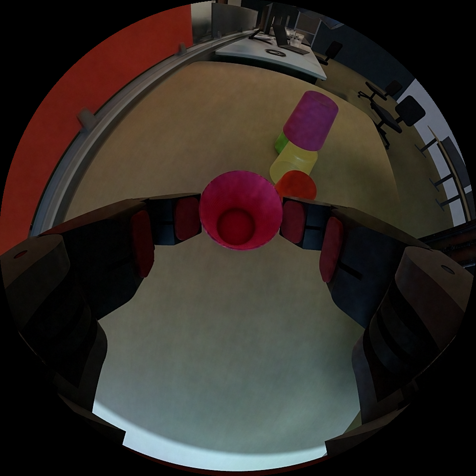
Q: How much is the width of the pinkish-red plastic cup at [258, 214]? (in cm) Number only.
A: 7.7
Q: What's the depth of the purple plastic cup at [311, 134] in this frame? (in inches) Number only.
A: 7.6
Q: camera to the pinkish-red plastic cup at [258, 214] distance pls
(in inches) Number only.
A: 8.0
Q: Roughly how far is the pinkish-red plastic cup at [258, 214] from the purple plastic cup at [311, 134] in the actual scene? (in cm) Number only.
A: 14.9
